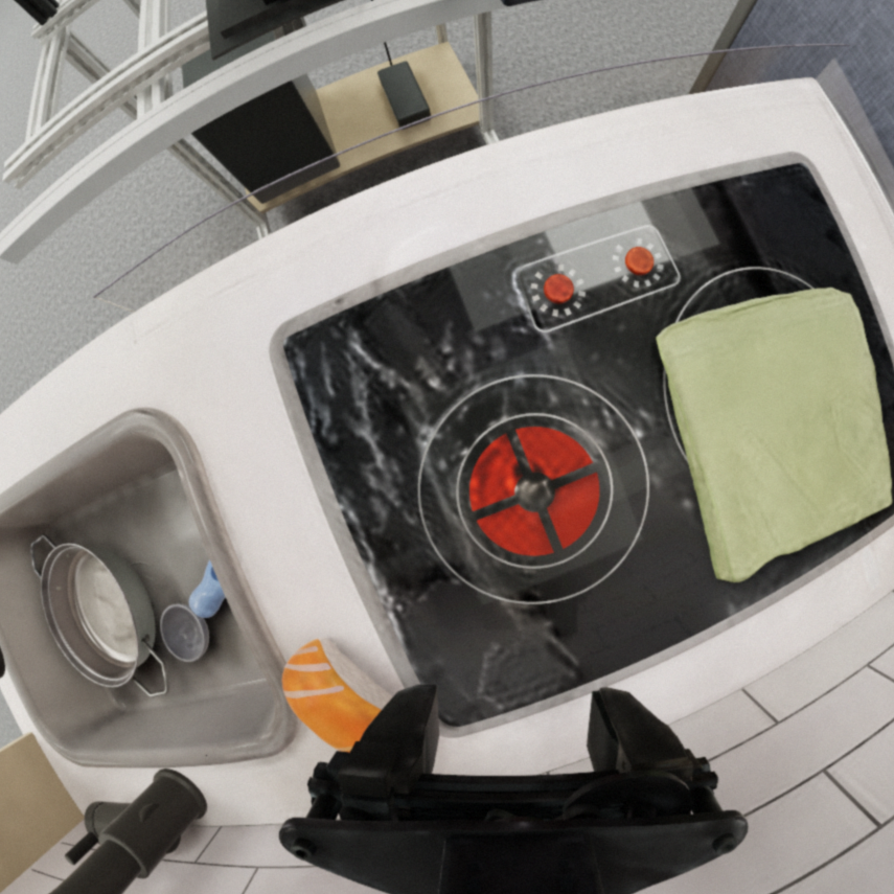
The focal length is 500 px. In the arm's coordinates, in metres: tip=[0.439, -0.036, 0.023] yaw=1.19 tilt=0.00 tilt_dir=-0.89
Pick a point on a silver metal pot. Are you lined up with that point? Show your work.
Silver metal pot: at (78, 612)
Spot straight below the gripper: (509, 651)
Gap right in the picture ≈ -0.313 m
Gap up in the picture ≈ -0.044 m (as if seen from straight overhead; perspective puts the point's pixel above the landing spot)
Picture right, in the arm's axes = (cos(yaw), sin(yaw)) = (cos(1.19), sin(1.19)) = (0.372, 0.928)
Picture up, in the arm's axes = (-sin(yaw), cos(yaw)) = (-0.928, 0.372)
Move = gap right * picture right + gap up * picture up = -0.313 * (0.372, 0.928) + (-0.044) * (-0.928, 0.372) = (-0.076, -0.307) m
New position = tip + move = (0.439, -0.036) + (-0.076, -0.307) = (0.363, -0.343) m
Length of the move = sqrt((-0.076)^2 + (-0.307)^2) = 0.316 m
Lined up (within 0.02 m)? 0.316 >= 0.02, so no
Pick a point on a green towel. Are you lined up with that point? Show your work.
Green towel: at (742, 405)
Spot straight below the gripper: (509, 651)
Gap right in the picture ≈ 0.094 m
Gap up in the picture ≈ 0.101 m
Picture right, in the arm's axes = (cos(yaw), sin(yaw)) = (cos(1.19), sin(1.19)) = (0.372, 0.928)
Picture up, in the arm's axes = (-sin(yaw), cos(yaw)) = (-0.928, 0.372)
Move = gap right * picture right + gap up * picture up = 0.094 * (0.372, 0.928) + 0.101 * (-0.928, 0.372) = (-0.059, 0.125) m
New position = tip + move = (0.439, -0.036) + (-0.059, 0.125) = (0.380, 0.089) m
Length of the move = sqrt((-0.059)^2 + 0.125^2) = 0.138 m
Lined up (within 0.02 m)? 0.138 >= 0.02, so no
